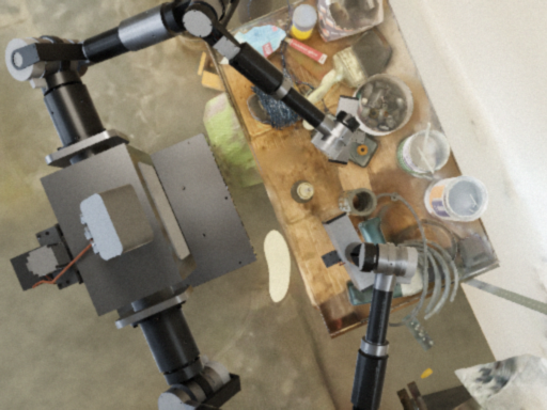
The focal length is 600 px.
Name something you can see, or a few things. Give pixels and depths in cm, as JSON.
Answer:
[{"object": "wide paint brush", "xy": [370, 54], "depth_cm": 155.7}, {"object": "grey steel coil spring", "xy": [370, 202], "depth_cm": 141.1}]

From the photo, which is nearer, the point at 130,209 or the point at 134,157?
the point at 130,209

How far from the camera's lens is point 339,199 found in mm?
1553

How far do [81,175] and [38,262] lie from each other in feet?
0.729

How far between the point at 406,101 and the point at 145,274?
2.606ft

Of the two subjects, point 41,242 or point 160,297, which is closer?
point 160,297

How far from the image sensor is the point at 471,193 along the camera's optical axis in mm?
1516

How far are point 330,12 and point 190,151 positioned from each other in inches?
33.22

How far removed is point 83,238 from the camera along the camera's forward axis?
3.919ft

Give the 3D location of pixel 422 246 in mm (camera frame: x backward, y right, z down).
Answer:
(-1527, 376, 104)

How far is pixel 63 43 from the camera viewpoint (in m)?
1.243

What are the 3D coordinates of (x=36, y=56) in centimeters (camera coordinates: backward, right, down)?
(-118.7, -46.5, -29.3)

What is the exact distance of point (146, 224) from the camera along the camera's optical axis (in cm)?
103.7

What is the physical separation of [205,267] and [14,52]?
113.9cm

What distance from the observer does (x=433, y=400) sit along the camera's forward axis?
8.191 feet

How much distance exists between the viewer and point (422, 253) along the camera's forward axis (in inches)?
60.71

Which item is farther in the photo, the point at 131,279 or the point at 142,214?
the point at 131,279

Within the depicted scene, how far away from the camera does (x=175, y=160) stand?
2.183m
